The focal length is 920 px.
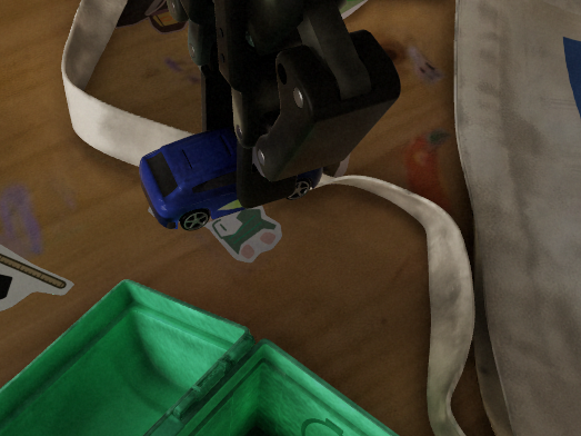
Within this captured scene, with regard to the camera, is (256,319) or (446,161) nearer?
(256,319)

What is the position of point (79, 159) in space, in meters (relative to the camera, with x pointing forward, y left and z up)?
(0.472, 0.109, 0.030)

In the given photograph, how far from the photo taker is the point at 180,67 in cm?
52.1

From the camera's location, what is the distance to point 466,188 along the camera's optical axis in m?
0.48

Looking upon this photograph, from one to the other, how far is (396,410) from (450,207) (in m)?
0.12

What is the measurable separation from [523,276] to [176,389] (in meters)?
0.17

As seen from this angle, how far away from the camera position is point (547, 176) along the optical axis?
47.7 cm

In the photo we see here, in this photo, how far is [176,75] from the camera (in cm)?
51.7

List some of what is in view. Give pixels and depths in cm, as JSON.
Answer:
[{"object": "blue toy car", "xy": [192, 182], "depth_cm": 33.0}]

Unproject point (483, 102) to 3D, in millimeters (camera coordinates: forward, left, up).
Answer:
(506, -104, 62)

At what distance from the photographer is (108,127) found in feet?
1.50

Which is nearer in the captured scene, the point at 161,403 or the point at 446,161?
the point at 161,403

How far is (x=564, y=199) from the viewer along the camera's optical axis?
1.524ft

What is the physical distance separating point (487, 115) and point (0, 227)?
0.26 metres

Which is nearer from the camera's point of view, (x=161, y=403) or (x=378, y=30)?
(x=161, y=403)

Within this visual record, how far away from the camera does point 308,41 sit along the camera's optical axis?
250 millimetres

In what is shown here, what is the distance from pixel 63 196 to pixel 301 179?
0.16m

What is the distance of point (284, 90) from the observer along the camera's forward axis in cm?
25.1
